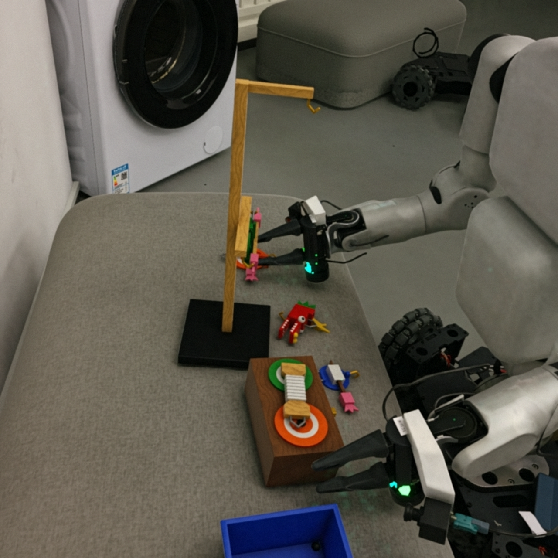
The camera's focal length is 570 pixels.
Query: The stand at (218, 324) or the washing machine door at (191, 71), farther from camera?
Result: the washing machine door
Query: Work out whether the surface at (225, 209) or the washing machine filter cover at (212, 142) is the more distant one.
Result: the washing machine filter cover at (212, 142)
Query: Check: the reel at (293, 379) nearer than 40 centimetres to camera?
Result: no
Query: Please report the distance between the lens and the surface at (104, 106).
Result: around 153.4 centimetres
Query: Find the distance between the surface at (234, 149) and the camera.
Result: around 65.7 centimetres
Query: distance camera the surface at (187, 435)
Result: around 70.7 centimetres
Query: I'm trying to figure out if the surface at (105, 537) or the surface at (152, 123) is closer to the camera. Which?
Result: the surface at (105, 537)
